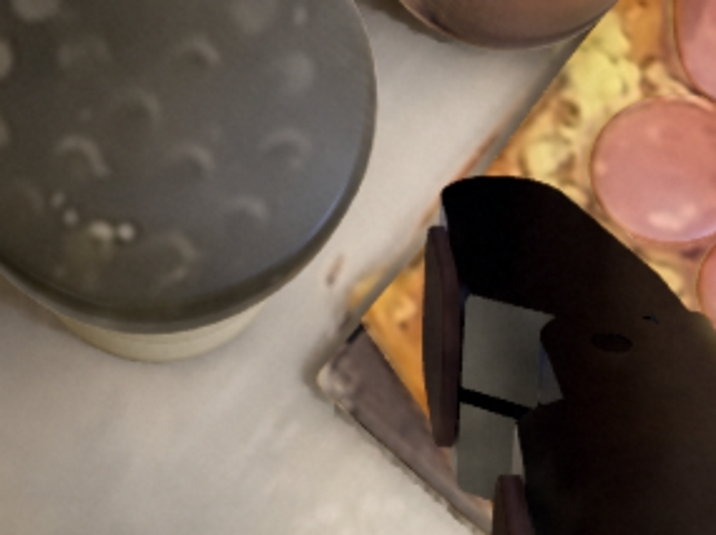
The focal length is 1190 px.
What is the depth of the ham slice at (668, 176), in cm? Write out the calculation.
Physical span ≈ 3.7 cm
Edge pixels: (668, 93), (668, 245)
Span in the image = 245 - 93 = 152 px
Distance from the camera = focal length × physical span / span in the image = 1190 × 3.7 / 152 = 29.0 cm
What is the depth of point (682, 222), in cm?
27.5
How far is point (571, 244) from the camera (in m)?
0.179
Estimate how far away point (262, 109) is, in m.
0.194
